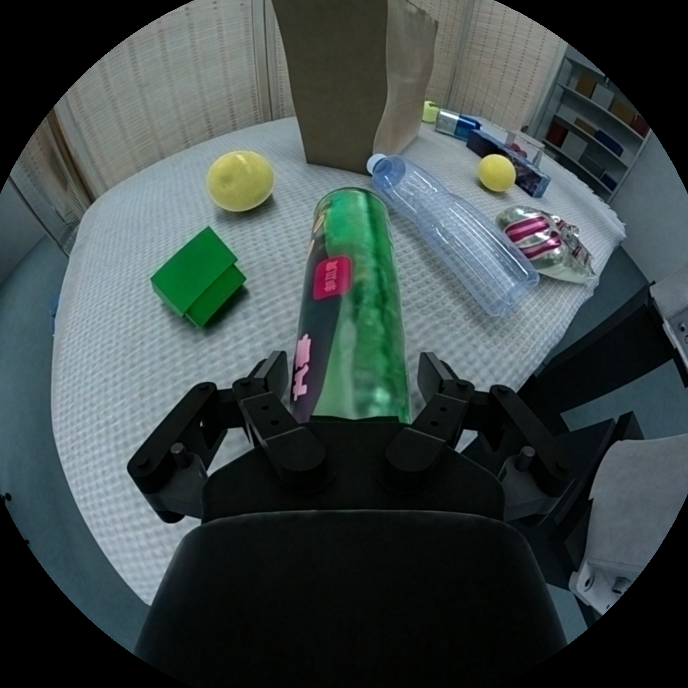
what is distance of the blue box @ (537, 180) to the camera
Answer in a sentence.
Along the camera's viewing axis, the blue box @ (537, 180) is 305 millimeters out.
How much farther from the camera is point (558, 391) than the water bottle @ (479, 270)? Answer in a sentence.
Subtracting the depth of the water bottle @ (479, 270) from that of point (558, 391) gives 383 millimeters.
The yellow pear @ (226, 185) and the green can @ (342, 352): which is further from the camera? Answer in a sentence.
From the camera's viewpoint, the farther of the yellow pear @ (226, 185) and the green can @ (342, 352) is the yellow pear.
Is point (345, 120) or point (513, 359) the nearer one? Answer in a sentence.
Of point (345, 120) and point (513, 359), the one in front from the camera's view is point (513, 359).
Checking: how far is point (368, 398) from my camera right now? Tell me briefly.
The camera sees point (368, 398) at a depth of 105 millimeters.
What's the distance to point (459, 318) from the camera position? Answer in a sentence.
Relative to the camera, point (459, 318) sits at a depth of 201 millimeters.
